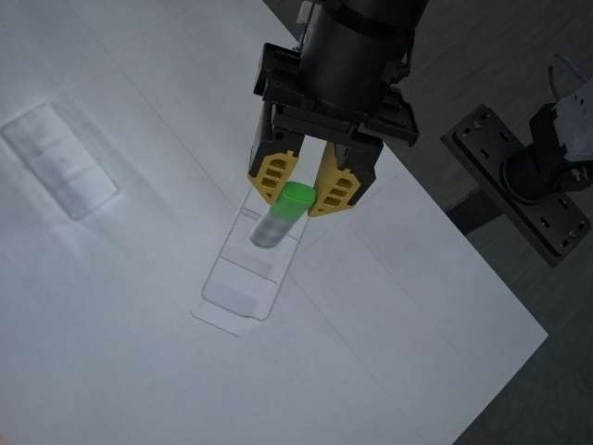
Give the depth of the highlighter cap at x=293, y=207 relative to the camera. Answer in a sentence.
Judging by eye, the highlighter cap at x=293, y=207 is 438 mm from the camera.

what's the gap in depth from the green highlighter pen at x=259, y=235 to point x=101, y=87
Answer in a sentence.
The camera's distance to point x=101, y=87 is greater than its distance to the green highlighter pen at x=259, y=235 by 162 mm.

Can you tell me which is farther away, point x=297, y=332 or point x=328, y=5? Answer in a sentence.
Of the two, point x=297, y=332 and point x=328, y=5, the farther is point x=297, y=332.

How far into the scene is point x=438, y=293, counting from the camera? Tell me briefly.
The distance between the lens and point x=438, y=293 is 704 mm.

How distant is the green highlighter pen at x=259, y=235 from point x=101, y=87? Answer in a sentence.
Going straight from point x=101, y=87 to the green highlighter pen at x=259, y=235 covers 286 mm.

